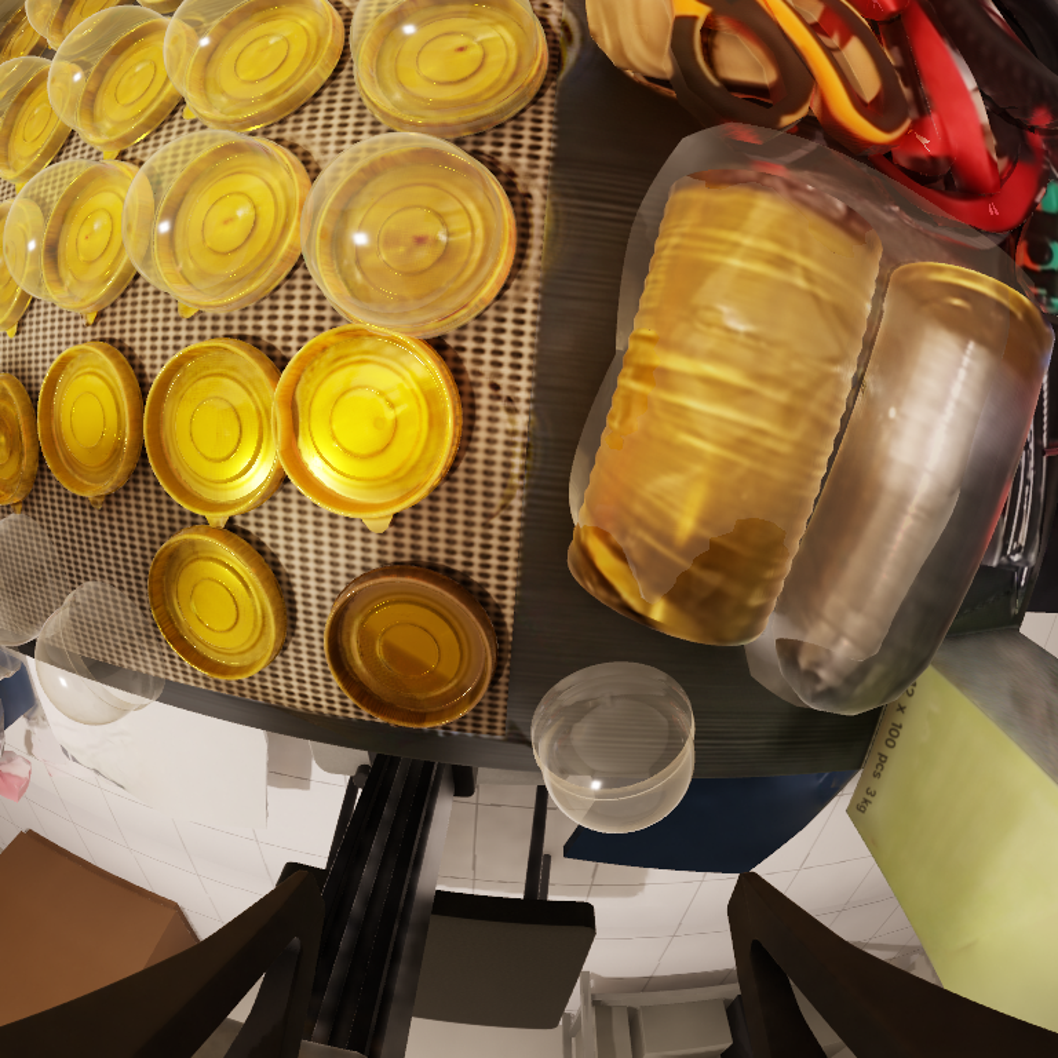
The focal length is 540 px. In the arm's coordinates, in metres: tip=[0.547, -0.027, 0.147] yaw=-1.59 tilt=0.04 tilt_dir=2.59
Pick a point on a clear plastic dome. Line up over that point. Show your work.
Clear plastic dome: pixel (597, 773)
Spot straight below the gripper: (533, 643)
Offset right in the picture ≈ 0.023 m
Offset up in the picture ≈ -0.029 m
Picture right, in the arm's axes = (cos(yaw), sin(yaw)) = (cos(-1.59), sin(-1.59)) = (-0.019, -1.000)
Picture up, in the arm's axes = (-sin(yaw), cos(yaw)) = (1.000, -0.019)
Move = offset right · picture right + offset up · picture up = 0.023 · (-0.019, -1.000) + (-0.029) · (1.000, -0.019) = (-0.029, -0.022) m
Goal = tip + move = (0.547, -0.027) + (-0.029, -0.022) = (0.518, -0.049) m
Length of the move = √((-0.029)² + (-0.022)²) = 0.036 m
Lined up already (within 0.02 m)? 0.036 ≥ 0.02, so no
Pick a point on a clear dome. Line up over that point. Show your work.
Clear dome: pixel (423, 276)
Spot straight below the gripper: (533, 643)
Offset right in the picture ≈ -0.029 m
Offset up in the picture ≈ 0.127 m
Picture right, in the arm's axes = (cos(yaw), sin(yaw)) = (cos(-1.59), sin(-1.59)) = (-0.019, -1.000)
Picture up, in the arm's axes = (-sin(yaw), cos(yaw)) = (1.000, -0.019)
Move = offset right · picture right + offset up · picture up = -0.029 · (-0.019, -1.000) + 0.127 · (1.000, -0.019) = (0.128, 0.027) m
Goal = tip + move = (0.547, -0.027) + (0.128, 0.027) = (0.675, 0.000) m
Length of the move = √(0.128² + 0.027²) = 0.131 m
Lined up already (within 0.02 m)? 0.131 ≥ 0.02, so no
